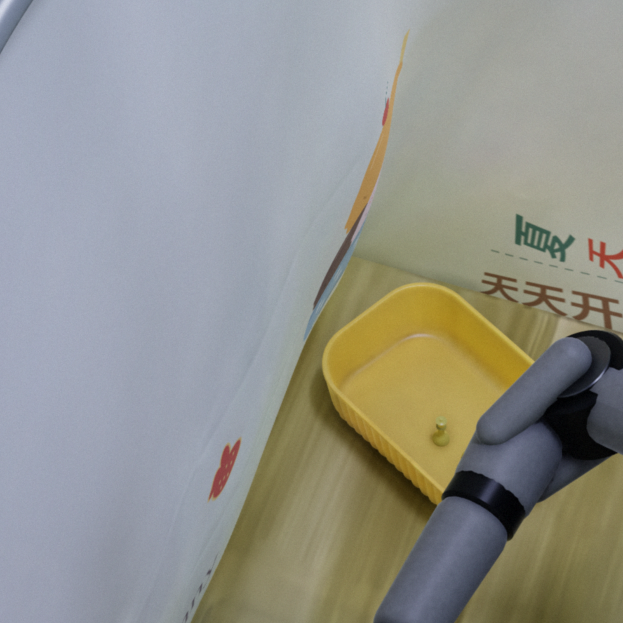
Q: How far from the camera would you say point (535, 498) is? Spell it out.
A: Five feet.
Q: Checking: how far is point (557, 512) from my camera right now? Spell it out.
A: Six feet.
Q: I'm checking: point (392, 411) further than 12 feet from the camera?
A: No.
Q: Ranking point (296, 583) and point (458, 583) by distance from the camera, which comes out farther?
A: Point (296, 583).
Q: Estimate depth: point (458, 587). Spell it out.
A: Five feet.
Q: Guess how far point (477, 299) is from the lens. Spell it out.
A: Seven feet.
